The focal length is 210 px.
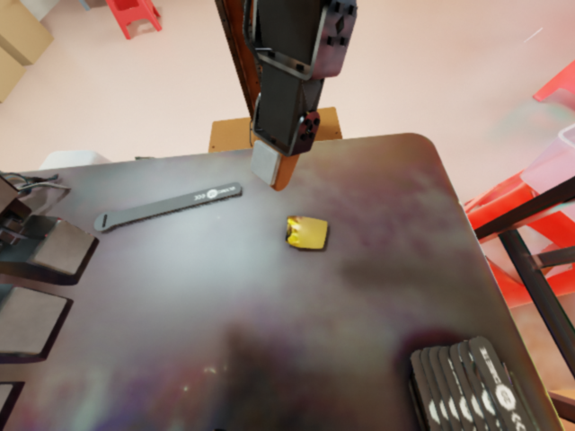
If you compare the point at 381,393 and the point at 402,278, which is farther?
the point at 402,278

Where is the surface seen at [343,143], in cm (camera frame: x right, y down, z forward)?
(8.5, -10.8, 31.0)

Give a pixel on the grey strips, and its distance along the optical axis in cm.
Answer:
(506, 409), 15.4 cm

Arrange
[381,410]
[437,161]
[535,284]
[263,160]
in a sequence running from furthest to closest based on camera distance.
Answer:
[535,284] > [437,161] > [381,410] > [263,160]

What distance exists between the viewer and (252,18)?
56.9 centimetres

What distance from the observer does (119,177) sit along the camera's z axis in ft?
1.082

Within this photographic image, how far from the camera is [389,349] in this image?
0.639 ft

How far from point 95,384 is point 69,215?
228mm

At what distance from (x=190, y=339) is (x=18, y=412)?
17.0 cm

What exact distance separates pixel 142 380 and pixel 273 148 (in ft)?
0.825

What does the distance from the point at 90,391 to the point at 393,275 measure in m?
0.322

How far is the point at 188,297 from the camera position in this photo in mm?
237

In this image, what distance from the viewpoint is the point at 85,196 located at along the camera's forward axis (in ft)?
1.051

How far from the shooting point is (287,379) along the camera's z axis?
7.65 inches

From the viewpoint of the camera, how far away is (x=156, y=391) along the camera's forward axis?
0.202 meters

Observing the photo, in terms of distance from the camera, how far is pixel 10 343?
3.81 inches

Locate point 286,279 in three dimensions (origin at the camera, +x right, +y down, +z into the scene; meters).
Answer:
(0.000, 0.071, 0.234)
